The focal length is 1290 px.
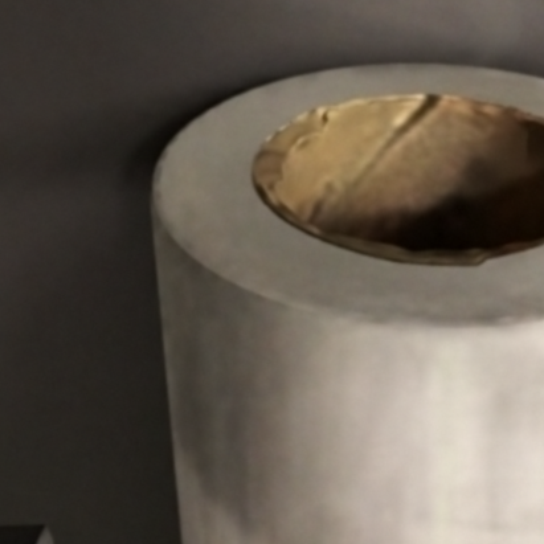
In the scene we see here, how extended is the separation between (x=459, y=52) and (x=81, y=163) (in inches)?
2.20

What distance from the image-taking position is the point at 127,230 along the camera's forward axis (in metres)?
0.191

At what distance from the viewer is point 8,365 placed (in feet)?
0.671

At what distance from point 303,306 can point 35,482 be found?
10.5cm

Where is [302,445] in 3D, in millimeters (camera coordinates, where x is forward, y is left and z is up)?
(134, -3, -18)

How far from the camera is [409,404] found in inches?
4.99

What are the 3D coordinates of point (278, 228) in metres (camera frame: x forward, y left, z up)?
(0.138, -0.001, 0.005)

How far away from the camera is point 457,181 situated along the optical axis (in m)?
0.170

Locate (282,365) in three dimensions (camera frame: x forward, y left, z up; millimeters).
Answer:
(130, -1, -9)

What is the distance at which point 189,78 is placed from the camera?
178 mm

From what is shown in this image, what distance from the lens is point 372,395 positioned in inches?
5.00

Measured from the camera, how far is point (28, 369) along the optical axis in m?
0.205

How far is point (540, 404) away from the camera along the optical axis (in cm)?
12.7

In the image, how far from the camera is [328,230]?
17.1 cm
